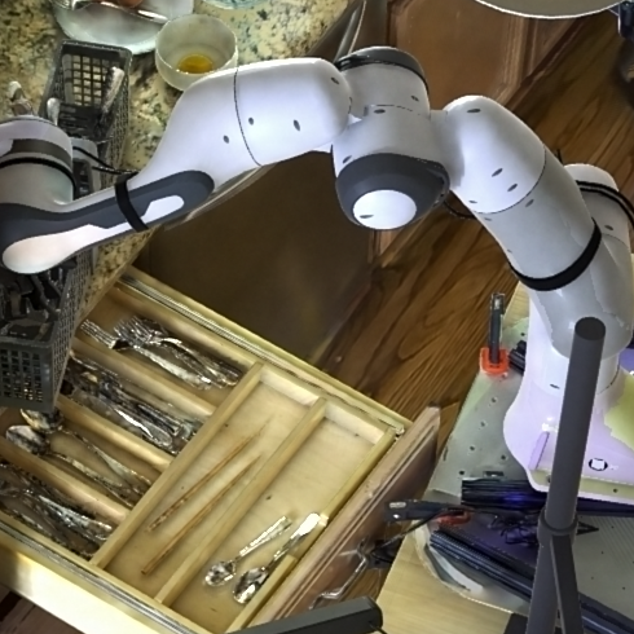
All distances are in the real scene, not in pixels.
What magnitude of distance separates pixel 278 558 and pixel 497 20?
141.4 centimetres

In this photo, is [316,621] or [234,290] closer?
[316,621]

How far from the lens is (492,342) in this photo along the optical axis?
4.17 meters

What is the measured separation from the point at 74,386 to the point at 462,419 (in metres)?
0.49

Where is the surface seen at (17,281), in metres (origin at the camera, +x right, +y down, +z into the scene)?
(-0.344, -0.041, 3.775)

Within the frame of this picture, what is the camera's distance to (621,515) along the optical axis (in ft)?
13.25

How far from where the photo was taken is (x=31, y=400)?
3.99m

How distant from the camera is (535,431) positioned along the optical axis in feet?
13.02

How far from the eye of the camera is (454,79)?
512.2 cm

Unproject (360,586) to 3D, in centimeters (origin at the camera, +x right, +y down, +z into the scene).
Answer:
(6.5, 40.6, 495.2)

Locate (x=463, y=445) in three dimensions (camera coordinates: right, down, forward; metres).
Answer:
(0.183, 0.160, 4.105)

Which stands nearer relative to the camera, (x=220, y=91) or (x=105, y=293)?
(x=220, y=91)

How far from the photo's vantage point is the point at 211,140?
3534 millimetres

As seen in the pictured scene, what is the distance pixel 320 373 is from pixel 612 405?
413 mm

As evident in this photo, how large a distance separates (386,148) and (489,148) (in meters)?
0.12

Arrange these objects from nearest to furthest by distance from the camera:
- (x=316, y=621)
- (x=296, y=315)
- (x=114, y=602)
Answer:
(x=316, y=621)
(x=114, y=602)
(x=296, y=315)

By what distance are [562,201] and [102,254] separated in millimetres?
736

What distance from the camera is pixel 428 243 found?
5.36 m

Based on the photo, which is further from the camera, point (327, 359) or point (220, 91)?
point (327, 359)

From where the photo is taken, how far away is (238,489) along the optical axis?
160.68 inches

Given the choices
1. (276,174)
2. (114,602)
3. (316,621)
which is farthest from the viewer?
(276,174)

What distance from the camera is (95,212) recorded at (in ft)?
11.63

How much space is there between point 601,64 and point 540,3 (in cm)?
325.5
